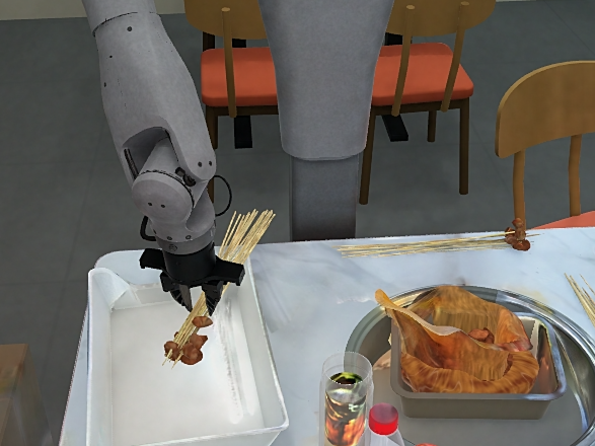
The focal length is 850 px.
Operator: From the camera, how far is the orange stained plastic bag seen at [426, 364] in metres? Format: JSON
Robot: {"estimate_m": 1.30}
Operator: How far does the camera sit from the small metal tray seen at [543, 353] in metres? Format: JSON
Robot: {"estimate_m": 1.33}
Operator: Estimate how far from the lens the spot at pixel [587, 78] is. Answer in metres. Format: JSON
Robot: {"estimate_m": 2.01}
Operator: Which one is closer up, the spot at pixel [134, 123] or the spot at pixel [261, 415]? Format: JSON
Robot: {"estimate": "spot at pixel [134, 123]"}
Operator: How far into the scene is the spot at pixel [249, 270], counting from the camera in metres? Format: JSON
Robot: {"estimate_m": 1.36}
Operator: How much distance lies between the orange stained plastic bag seen at [426, 364] and the small metal tray seen at [543, 353], point to point in metres? Format: JSON
Robot: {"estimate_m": 0.19}
